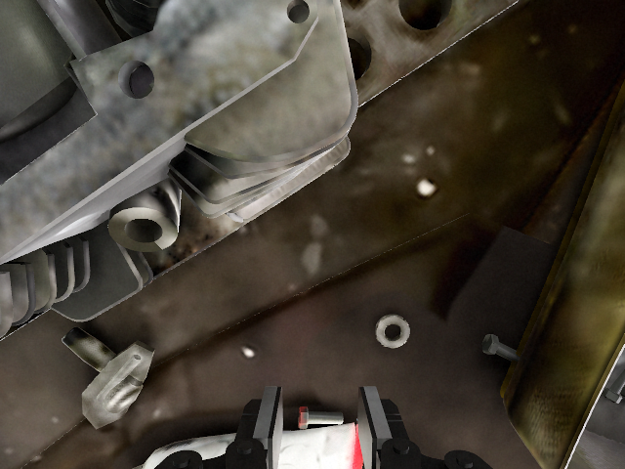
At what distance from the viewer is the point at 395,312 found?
20.0 centimetres

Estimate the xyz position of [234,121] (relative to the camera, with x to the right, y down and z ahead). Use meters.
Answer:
(-0.017, -0.025, 0.102)

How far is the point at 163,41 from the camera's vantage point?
0.095 meters

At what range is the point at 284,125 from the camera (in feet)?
0.331

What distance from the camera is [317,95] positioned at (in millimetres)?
99

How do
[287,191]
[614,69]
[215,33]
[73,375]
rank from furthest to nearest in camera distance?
[73,375], [614,69], [287,191], [215,33]

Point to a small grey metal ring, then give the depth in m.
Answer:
(382,323), 0.198 m

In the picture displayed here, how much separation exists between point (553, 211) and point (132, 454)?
0.722 feet

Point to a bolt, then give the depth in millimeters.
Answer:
(306, 417), 199 millimeters

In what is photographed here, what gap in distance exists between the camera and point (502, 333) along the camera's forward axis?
202 mm

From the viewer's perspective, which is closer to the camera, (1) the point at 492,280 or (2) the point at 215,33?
(2) the point at 215,33

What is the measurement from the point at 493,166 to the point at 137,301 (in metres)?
0.165

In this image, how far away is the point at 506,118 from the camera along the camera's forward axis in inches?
7.37

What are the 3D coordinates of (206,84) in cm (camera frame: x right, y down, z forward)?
(-2.3, -3.2, 9.6)

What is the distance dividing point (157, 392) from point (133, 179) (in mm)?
128

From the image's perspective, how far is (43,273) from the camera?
0.132 meters

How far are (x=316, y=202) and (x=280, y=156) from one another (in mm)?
91

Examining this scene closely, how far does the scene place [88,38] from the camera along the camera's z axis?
0.103 m

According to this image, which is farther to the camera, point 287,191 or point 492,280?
point 492,280
